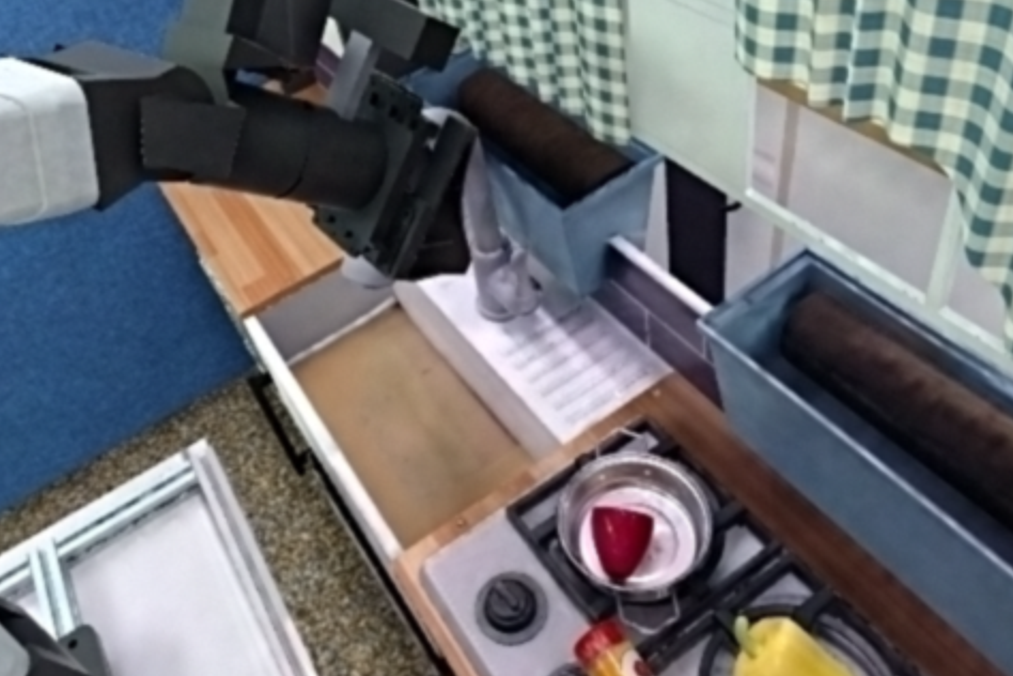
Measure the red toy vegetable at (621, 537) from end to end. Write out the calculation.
Actual span ≈ 4.4 cm
Edge pixels: (621, 509), (621, 579)
Span in the image = 579 - 509 = 70 px
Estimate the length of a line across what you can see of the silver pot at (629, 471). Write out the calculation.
Actual span ≈ 9.6 cm
Edge pixels: (587, 464), (684, 583)
Span in the image = sqrt((684 - 587)^2 + (583 - 464)^2) = 154 px
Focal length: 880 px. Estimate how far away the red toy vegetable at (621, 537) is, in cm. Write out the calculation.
Distance = focal length * actual span / span in the image = 880 * 4.4 / 70 = 55.3 cm
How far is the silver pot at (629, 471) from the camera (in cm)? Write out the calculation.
Distance = focal length * actual span / span in the image = 880 * 9.6 / 154 = 54.9 cm
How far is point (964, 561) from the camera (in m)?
0.440
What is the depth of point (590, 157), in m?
0.703
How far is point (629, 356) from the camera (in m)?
0.740
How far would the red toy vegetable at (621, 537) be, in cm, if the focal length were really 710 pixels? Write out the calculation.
Distance = focal length * actual span / span in the image = 710 * 4.4 / 70 = 44.6 cm
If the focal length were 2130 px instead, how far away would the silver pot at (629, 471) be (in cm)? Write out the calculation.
Distance = focal length * actual span / span in the image = 2130 * 9.6 / 154 = 132.8 cm
